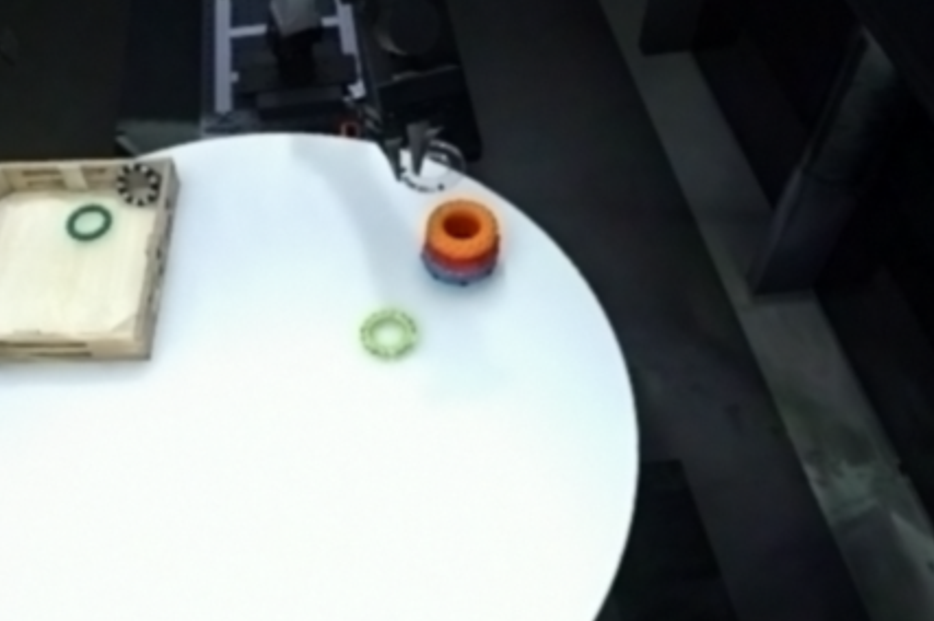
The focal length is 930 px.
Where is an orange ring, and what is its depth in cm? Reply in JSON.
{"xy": [488, 228], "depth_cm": 114.0}
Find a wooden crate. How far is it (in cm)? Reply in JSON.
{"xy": [5, 230], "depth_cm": 129.2}
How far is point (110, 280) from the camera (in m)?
1.226
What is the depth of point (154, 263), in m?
1.178
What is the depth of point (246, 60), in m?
1.645
